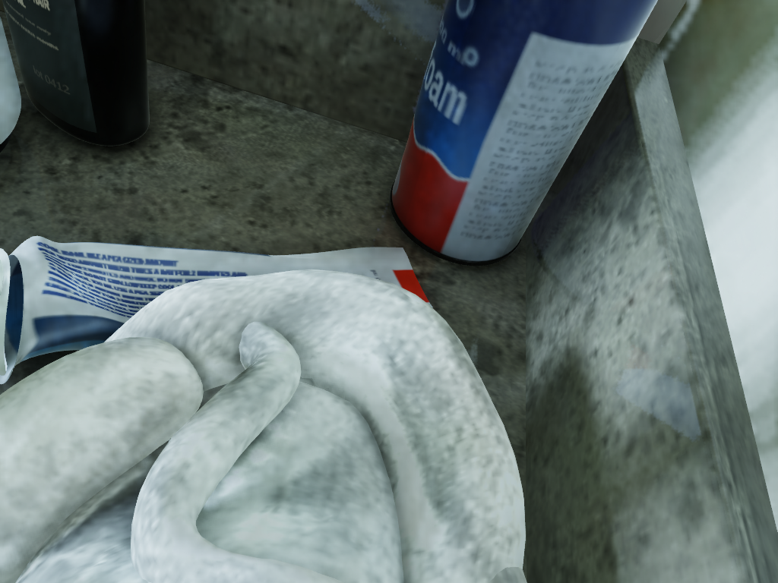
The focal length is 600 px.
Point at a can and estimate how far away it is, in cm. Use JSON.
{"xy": [510, 63], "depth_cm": 17.9}
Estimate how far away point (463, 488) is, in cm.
13.0
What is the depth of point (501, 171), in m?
0.207
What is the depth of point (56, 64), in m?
0.211
